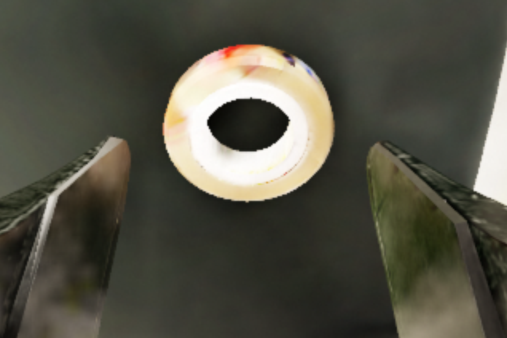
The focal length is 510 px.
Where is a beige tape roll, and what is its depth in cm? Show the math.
Position in the image: (287, 74)
Endpoints: (164, 122), (332, 122)
Apparent size = 332 - 164 = 168 px
Physical size ≈ 4.9 cm
Distance = focal length · physical size / apparent size = 510 · 4.9 / 168 = 14.9 cm
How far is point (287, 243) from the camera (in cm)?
18.9
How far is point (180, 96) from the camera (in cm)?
14.6
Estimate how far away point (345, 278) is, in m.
0.193
